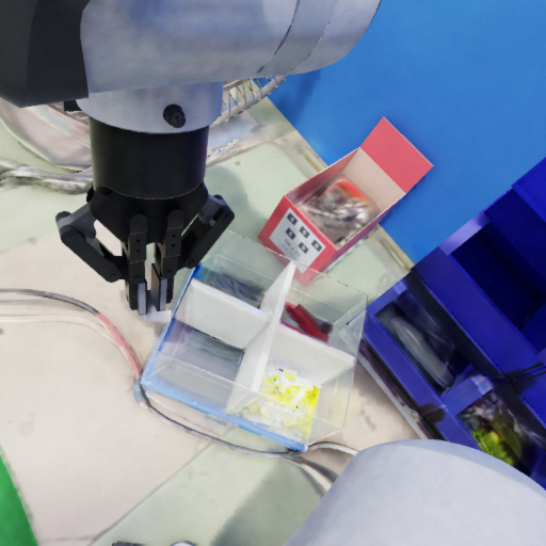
Looking through the camera, point (399, 504) is about 6.2 in away.
Looking through the camera, the clear plastic parts bin located at (251, 324) is about 19.9 in away.
Looking through the camera, the blue plastic parts bins located at (371, 340) is about 21.8 in away.
Looking through the camera, the electric cable located at (137, 394) is about 19.5 in away.
Looking through the camera, point (91, 417) is about 18.9 in away.
Looking through the camera, point (296, 312) is about 23.4 in away.
From the viewpoint of this photo, point (392, 276) is 28.2 in away.
